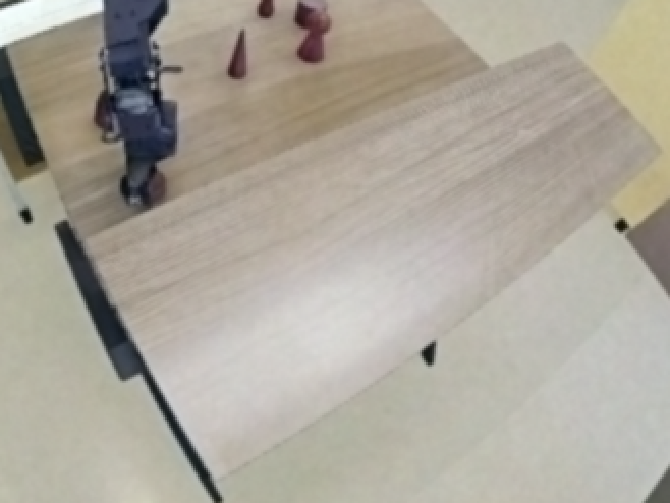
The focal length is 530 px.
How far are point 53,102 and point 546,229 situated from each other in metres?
0.564

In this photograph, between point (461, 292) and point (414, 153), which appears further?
point (414, 153)

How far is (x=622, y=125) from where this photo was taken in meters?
0.587

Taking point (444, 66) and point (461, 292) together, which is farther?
point (444, 66)

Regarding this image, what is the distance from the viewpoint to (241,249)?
397mm

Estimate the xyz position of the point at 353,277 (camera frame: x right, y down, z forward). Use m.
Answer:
(0.014, 0.020, 0.409)

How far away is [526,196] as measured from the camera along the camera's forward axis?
1.608ft

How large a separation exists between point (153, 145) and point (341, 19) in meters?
0.417

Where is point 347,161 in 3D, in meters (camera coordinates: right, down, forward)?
(0.011, -0.077, 0.457)

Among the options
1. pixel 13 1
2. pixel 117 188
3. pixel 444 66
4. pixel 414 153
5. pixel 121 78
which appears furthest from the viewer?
pixel 13 1

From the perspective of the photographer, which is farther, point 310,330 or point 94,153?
point 94,153

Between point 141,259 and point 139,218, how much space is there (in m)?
0.034

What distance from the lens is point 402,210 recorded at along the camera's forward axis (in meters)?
0.448

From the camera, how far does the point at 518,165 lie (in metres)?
0.506

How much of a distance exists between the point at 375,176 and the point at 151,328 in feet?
0.744

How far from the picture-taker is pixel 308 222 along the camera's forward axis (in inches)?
16.57

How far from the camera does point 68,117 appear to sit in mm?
555

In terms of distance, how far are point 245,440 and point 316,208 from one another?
0.190 m

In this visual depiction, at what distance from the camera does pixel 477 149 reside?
0.502 m

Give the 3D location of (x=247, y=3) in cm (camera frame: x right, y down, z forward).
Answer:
(-12.6, -35.9, 70.8)

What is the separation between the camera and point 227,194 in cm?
41.5

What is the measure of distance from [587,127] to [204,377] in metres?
0.496

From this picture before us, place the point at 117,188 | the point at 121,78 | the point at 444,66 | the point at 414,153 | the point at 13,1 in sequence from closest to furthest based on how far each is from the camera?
the point at 121,78, the point at 414,153, the point at 117,188, the point at 444,66, the point at 13,1
